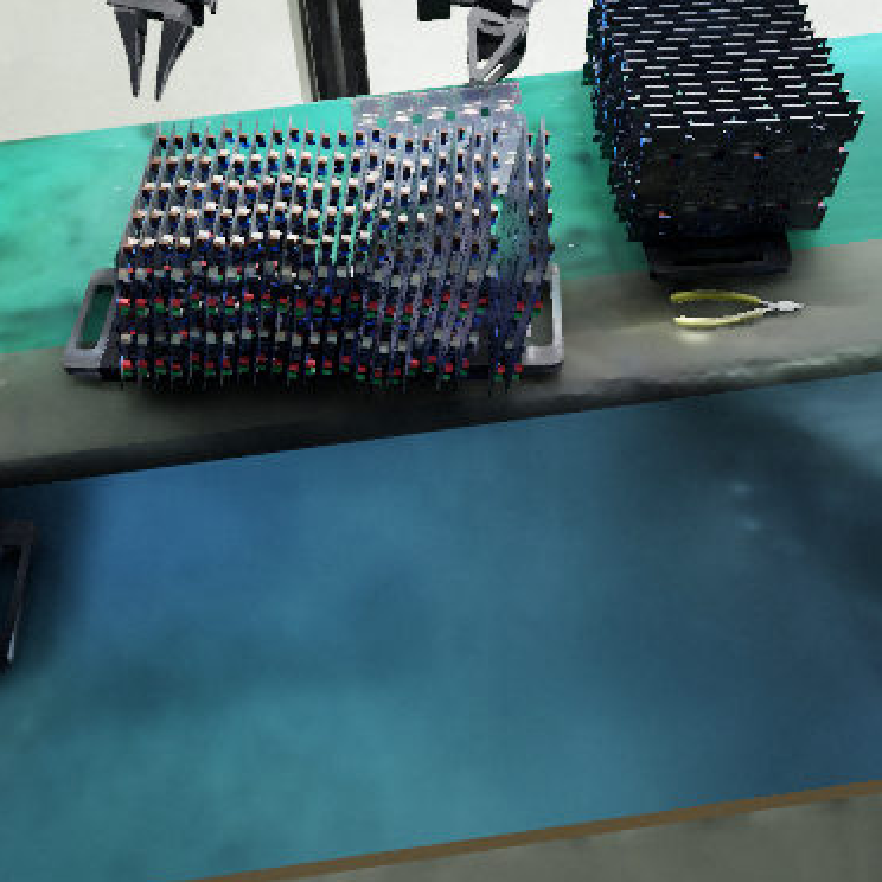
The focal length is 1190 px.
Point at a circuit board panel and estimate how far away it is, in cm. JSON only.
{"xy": [297, 337], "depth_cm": 108.3}
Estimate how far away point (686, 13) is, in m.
1.221
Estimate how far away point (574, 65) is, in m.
2.778
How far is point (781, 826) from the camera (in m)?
1.569
